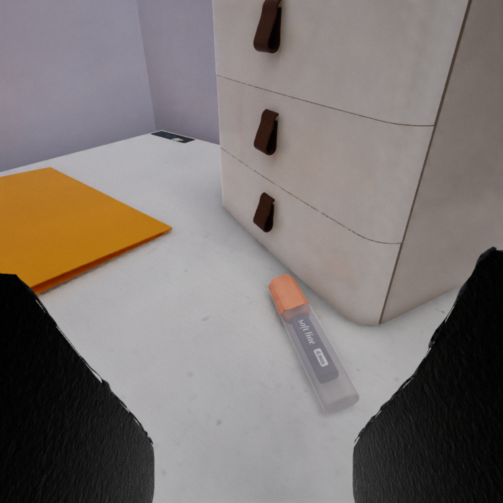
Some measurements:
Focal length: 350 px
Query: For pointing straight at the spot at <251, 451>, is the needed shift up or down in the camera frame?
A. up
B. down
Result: B. down
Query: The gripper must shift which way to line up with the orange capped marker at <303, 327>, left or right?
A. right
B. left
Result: A. right
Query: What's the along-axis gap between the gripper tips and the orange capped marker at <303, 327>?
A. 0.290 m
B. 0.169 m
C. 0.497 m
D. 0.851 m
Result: B. 0.169 m
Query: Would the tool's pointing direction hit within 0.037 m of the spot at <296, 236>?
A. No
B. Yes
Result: A. No
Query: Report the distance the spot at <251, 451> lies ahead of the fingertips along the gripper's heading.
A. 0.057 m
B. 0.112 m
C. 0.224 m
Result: B. 0.112 m
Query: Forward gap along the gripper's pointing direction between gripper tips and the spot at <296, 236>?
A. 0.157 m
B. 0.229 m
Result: B. 0.229 m
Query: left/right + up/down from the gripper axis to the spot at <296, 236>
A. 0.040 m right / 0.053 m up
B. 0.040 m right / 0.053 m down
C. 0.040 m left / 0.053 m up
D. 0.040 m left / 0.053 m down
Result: A. 0.040 m right / 0.053 m up
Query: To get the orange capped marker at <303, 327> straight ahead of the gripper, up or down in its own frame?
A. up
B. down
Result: B. down
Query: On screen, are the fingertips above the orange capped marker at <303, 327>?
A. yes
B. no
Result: B. no
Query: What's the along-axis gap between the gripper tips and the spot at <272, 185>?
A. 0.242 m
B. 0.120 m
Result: A. 0.242 m
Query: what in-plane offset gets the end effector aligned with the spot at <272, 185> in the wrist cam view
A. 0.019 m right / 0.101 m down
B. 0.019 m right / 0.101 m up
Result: B. 0.019 m right / 0.101 m up
